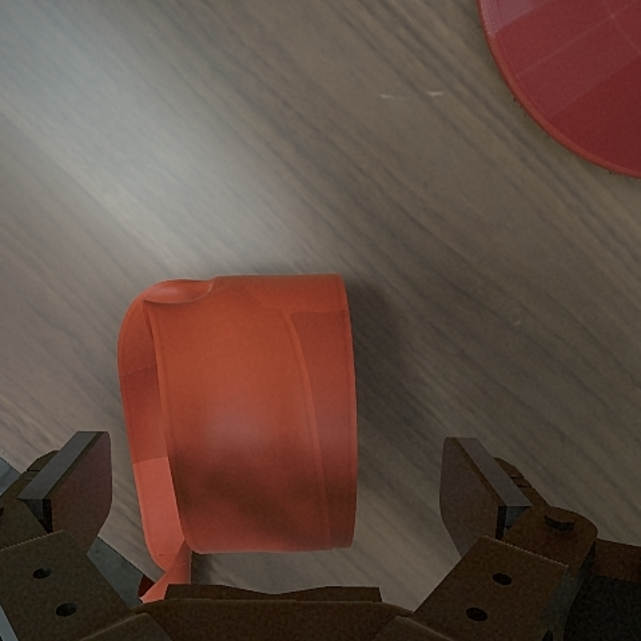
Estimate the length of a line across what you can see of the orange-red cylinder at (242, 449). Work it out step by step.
Physical size ≈ 8.0 cm
Endpoints: (227, 275), (252, 551)
Size in pixels = √((252 - 227)² + (551 - 275)²) = 277 px
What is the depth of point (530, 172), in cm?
22.3
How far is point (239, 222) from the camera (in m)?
0.226
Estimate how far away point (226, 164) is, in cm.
22.2
